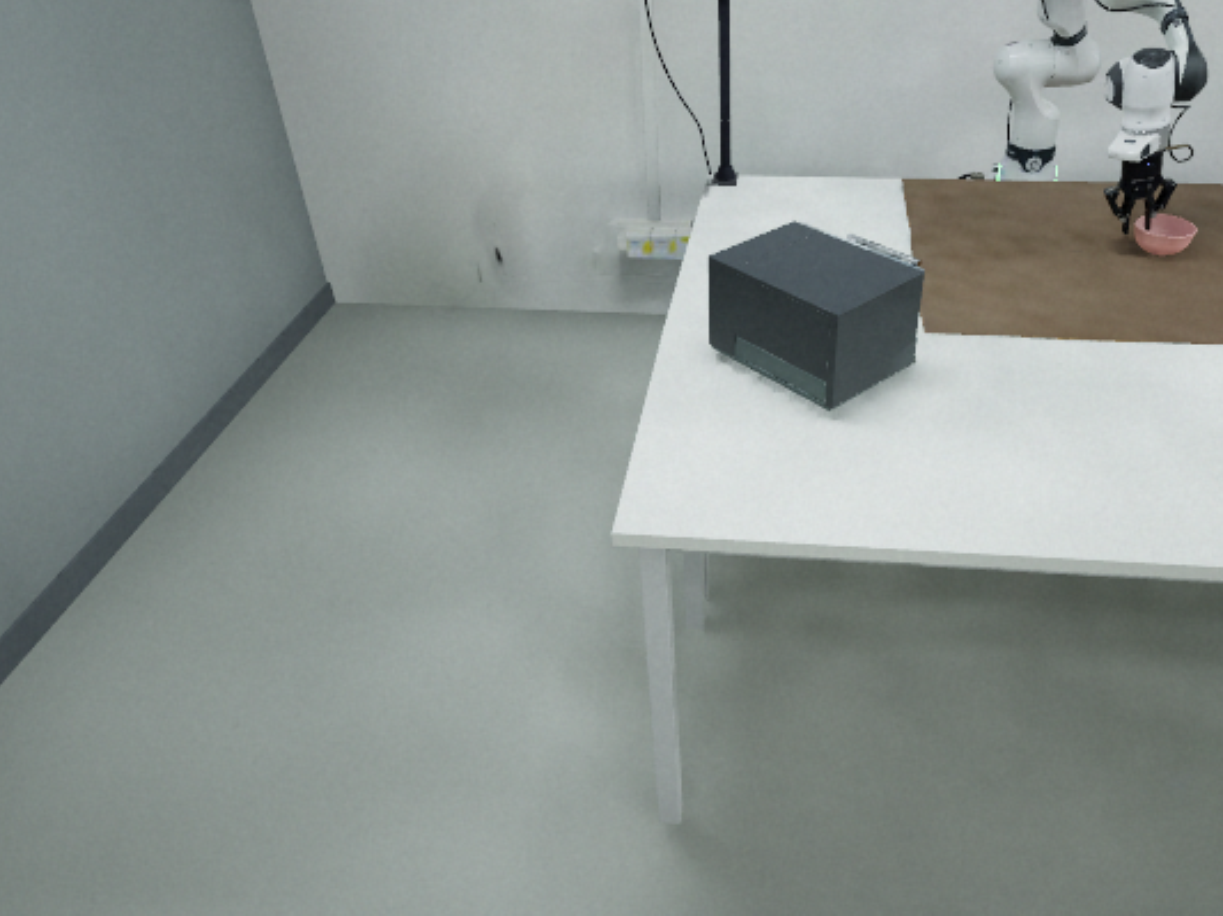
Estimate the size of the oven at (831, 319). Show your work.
Physical size: about 36.4 cm
Opposite edges: (709, 291), (917, 340)
Size in pixels = sqrt((917 - 709)^2 + (340 - 291)^2) = 214 px
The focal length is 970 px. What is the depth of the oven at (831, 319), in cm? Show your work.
Depth = focal length * physical size / size in pixels = 970 * 36.4 / 214 = 165.0 cm
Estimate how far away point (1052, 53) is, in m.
2.323
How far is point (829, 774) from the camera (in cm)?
191.2
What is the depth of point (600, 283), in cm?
340.4
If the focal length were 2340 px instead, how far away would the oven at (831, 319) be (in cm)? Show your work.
Depth = focal length * physical size / size in pixels = 2340 * 36.4 / 214 = 398.0 cm
